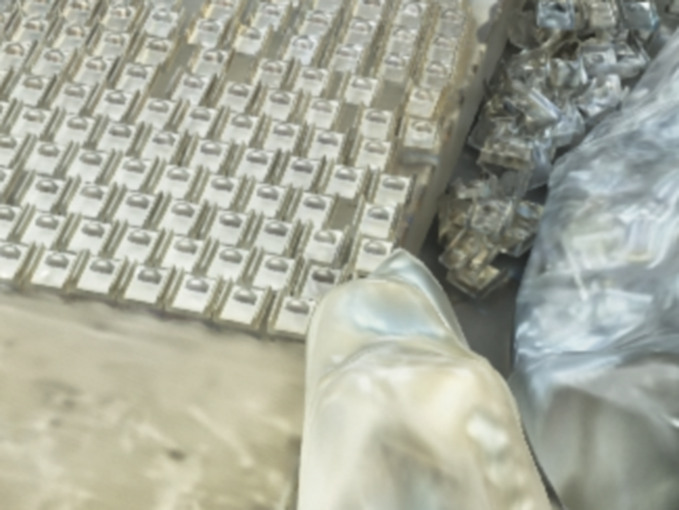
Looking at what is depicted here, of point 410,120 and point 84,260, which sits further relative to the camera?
point 410,120

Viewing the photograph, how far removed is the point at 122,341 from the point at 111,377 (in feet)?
0.048

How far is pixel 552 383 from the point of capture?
0.615m

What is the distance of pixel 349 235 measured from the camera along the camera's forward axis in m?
0.662

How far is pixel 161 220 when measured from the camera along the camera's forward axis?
0.657 meters

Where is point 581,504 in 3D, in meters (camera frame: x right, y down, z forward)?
(0.064, 0.066, 0.596)

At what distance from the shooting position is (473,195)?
701 millimetres

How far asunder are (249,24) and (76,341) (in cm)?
16.2

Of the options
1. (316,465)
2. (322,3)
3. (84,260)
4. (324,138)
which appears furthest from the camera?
(322,3)

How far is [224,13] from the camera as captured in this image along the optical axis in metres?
0.743

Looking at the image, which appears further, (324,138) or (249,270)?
(324,138)

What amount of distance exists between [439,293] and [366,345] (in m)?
0.025

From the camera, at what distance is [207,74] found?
716 millimetres

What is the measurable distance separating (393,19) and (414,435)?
0.241 meters

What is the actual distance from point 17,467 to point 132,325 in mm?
63

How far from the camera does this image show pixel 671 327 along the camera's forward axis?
639 mm

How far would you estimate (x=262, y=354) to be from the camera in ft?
2.031

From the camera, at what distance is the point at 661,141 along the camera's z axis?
72.5 centimetres

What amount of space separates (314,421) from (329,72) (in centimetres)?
19.6

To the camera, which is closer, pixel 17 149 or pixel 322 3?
pixel 17 149

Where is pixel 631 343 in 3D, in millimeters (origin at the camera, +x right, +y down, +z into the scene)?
(82, 25, 634)

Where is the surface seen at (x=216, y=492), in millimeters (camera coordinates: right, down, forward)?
(-31, 61, 577)

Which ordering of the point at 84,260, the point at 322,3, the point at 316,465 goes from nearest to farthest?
the point at 316,465 < the point at 84,260 < the point at 322,3
